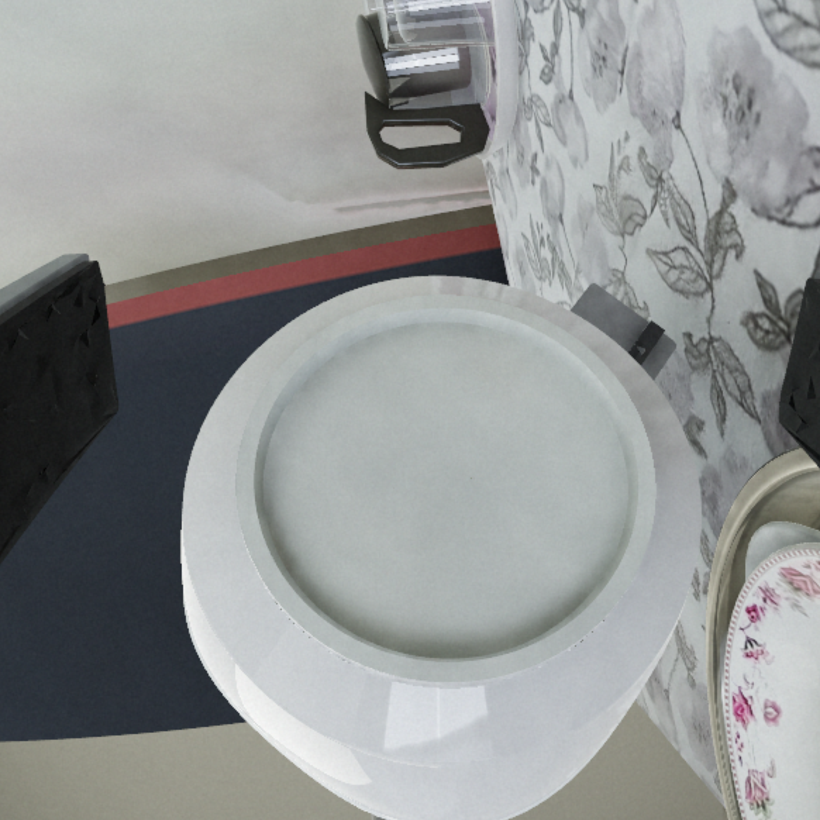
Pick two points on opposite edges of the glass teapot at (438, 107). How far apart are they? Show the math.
True size ≈ 10.3 cm
Edges: (364, 107), (481, 107)
Size in the image = 481 − 364 = 117 px
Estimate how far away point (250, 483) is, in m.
0.113
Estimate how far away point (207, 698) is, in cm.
87.4
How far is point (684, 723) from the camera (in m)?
0.413
